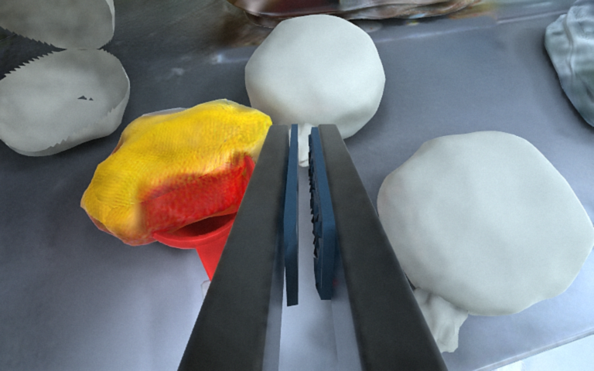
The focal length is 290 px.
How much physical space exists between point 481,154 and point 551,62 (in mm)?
160

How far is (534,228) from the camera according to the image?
10.1 centimetres

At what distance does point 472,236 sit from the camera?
10.2cm

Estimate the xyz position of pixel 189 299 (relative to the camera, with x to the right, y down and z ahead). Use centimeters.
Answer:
(-5.0, 5.4, 13.5)

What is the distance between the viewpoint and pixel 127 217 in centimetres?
11.1

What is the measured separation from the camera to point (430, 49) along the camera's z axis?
8.38 inches

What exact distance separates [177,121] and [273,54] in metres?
0.06

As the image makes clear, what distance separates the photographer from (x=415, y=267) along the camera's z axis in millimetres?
111

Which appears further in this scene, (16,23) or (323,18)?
(16,23)

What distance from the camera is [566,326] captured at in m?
0.13

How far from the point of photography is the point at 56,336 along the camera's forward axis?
12.9 centimetres

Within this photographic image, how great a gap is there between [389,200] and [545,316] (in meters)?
0.09

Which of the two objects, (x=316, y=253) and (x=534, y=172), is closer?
(x=316, y=253)

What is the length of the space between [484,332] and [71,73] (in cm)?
28.5

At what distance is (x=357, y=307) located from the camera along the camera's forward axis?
3.2 centimetres

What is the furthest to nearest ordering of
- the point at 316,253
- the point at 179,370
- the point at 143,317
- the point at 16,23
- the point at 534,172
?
the point at 16,23
the point at 143,317
the point at 534,172
the point at 316,253
the point at 179,370

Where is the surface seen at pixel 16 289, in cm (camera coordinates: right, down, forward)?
(-13.5, 5.0, 13.8)
